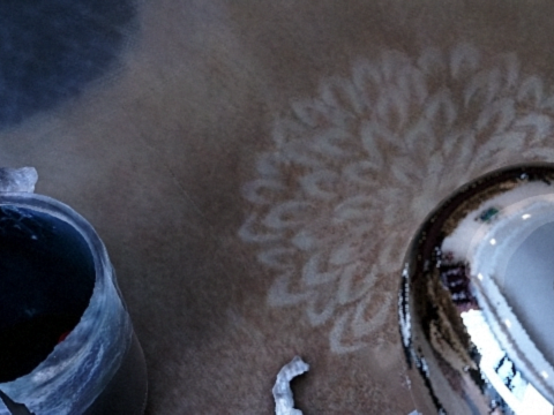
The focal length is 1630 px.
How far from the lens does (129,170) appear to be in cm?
200.6

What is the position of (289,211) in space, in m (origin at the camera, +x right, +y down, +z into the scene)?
(0.015, 0.005, 1.957)

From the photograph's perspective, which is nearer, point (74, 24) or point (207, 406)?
point (207, 406)

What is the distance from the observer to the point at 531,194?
0.696 m

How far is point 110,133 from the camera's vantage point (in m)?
2.035

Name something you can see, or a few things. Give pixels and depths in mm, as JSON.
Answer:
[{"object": "crumpled white tissue", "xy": [296, 363], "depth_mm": 1847}]

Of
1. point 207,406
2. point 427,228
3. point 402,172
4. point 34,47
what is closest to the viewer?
point 427,228

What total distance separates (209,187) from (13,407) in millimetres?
735

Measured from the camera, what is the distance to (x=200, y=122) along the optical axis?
2030 mm

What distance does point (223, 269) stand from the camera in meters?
1.928

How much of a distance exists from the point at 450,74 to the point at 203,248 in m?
0.383

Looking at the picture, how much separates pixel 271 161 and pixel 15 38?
0.392m

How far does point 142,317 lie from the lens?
1907 mm

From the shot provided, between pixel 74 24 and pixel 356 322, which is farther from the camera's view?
pixel 74 24

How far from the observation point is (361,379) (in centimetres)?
184.3

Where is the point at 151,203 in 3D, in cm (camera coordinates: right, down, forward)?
(-15.2, -0.5, 198.0)

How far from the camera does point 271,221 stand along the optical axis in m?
1.952

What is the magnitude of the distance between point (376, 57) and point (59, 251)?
51.9cm
